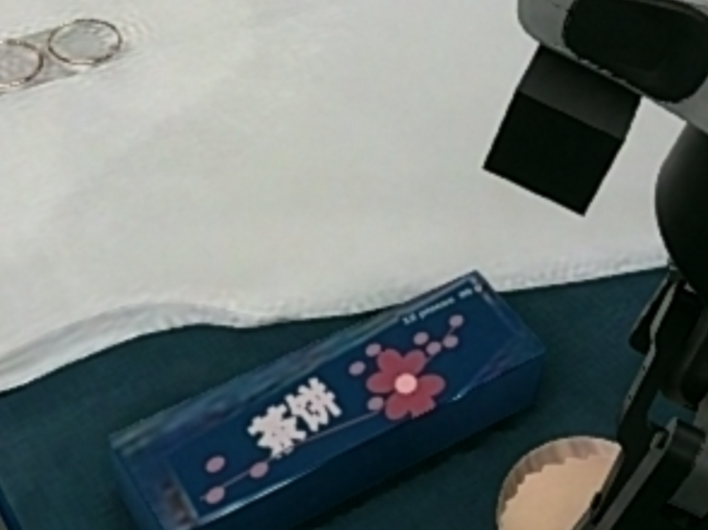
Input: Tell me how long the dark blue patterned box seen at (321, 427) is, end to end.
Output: 16.0 cm
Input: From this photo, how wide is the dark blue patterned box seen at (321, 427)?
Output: 5.8 cm
